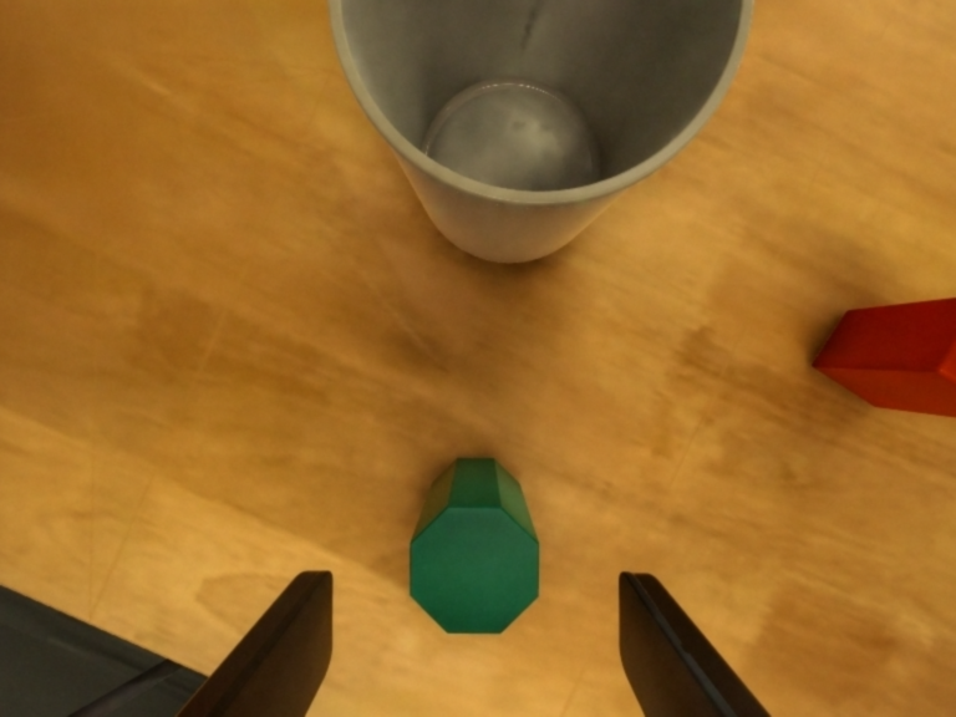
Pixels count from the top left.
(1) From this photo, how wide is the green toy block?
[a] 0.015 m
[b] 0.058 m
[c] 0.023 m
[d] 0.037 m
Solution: [d]
